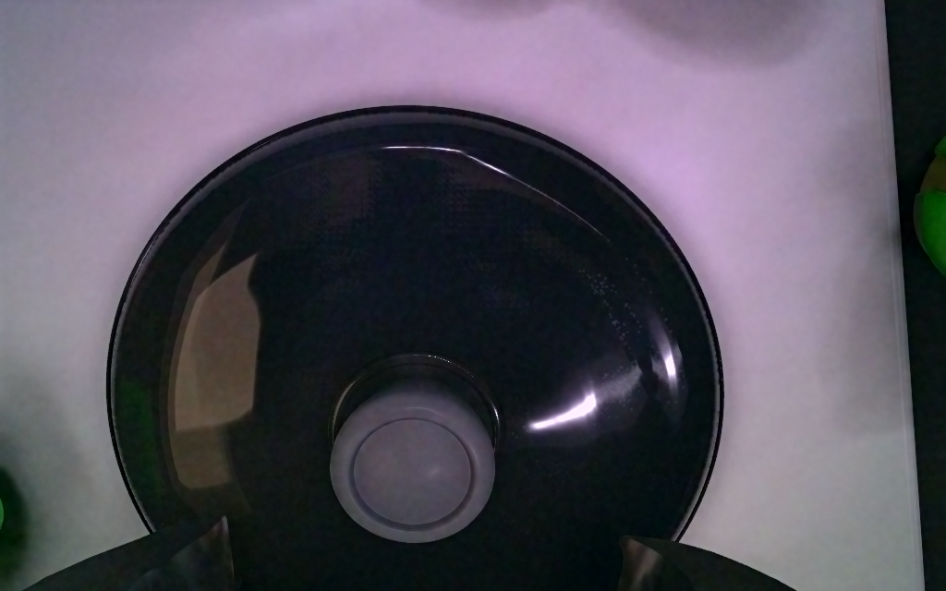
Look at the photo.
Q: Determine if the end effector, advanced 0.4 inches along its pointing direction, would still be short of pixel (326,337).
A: yes
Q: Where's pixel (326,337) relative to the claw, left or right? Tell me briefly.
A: Easy: left.
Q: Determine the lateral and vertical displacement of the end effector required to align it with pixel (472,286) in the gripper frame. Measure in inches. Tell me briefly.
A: You'd go 0.3 inches to the right and 1.4 inches up.
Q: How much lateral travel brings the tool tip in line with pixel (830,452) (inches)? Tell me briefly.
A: Best guess: 3.1 inches to the right.
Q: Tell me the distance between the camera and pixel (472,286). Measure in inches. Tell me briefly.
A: Looks like 5.0 inches.
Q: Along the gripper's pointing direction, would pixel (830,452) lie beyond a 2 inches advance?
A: no
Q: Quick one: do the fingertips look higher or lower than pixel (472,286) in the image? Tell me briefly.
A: In the image, the fingertips appear lower than pixel (472,286).
